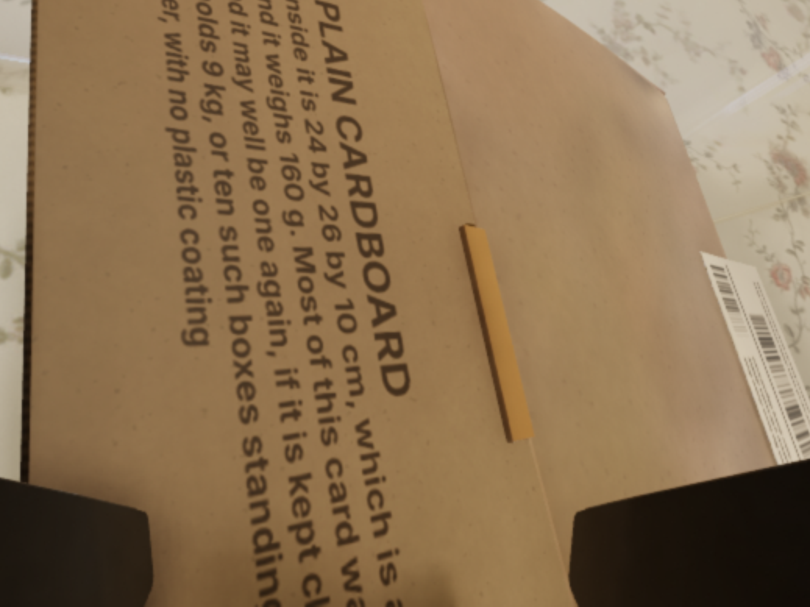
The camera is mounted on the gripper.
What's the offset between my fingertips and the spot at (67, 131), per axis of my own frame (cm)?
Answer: left: 5.1 centimetres, up: 5.4 centimetres, forward: 3.4 centimetres
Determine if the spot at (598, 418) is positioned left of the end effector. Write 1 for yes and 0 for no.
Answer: 0
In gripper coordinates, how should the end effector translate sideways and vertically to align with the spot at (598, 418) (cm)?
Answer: right: 6.4 centimetres, down: 2.4 centimetres
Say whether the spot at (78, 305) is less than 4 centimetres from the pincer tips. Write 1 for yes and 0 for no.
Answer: 0
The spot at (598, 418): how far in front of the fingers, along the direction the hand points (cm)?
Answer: 7.3 centimetres
